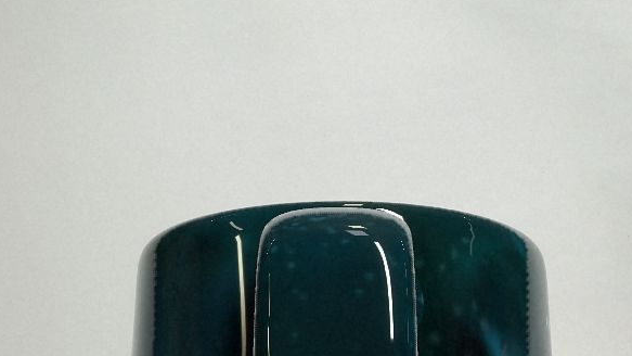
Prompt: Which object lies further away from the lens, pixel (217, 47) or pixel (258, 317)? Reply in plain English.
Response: That's pixel (217, 47).

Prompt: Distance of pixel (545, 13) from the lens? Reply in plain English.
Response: 516 millimeters, roughly.

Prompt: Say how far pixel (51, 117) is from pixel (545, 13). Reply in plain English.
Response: It comes to 284 millimeters.

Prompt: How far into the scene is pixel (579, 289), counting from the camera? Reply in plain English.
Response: It's about 341 millimeters away.

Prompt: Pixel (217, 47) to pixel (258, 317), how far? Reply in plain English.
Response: About 355 millimeters apart.

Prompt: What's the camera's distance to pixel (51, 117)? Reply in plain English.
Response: The camera is 417 millimeters from pixel (51, 117).

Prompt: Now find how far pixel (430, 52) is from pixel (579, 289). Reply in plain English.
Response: About 179 millimeters apart.

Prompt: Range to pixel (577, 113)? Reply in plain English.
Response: Approximately 436 millimeters.

